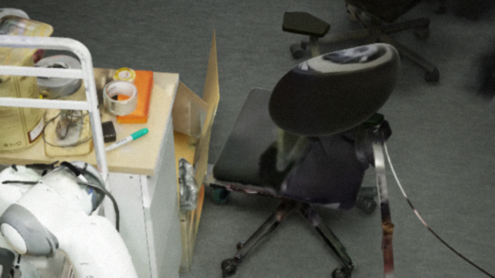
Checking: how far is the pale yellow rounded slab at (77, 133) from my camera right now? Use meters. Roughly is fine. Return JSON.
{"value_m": 2.7}

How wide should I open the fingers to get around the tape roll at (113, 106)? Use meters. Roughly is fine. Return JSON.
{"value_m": 0.1}

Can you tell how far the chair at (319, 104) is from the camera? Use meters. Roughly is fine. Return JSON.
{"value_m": 3.0}

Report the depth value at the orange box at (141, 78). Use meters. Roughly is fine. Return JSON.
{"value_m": 2.9}

